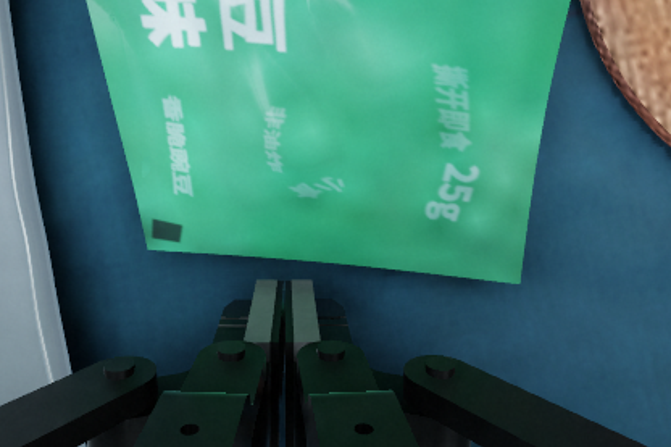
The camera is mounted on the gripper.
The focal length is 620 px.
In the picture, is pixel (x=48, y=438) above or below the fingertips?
Below.
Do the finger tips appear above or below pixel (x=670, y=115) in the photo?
Below.
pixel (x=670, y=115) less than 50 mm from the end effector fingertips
No.
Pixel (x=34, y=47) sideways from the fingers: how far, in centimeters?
left 6.8
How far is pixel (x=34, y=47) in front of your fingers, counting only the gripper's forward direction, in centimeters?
3.4
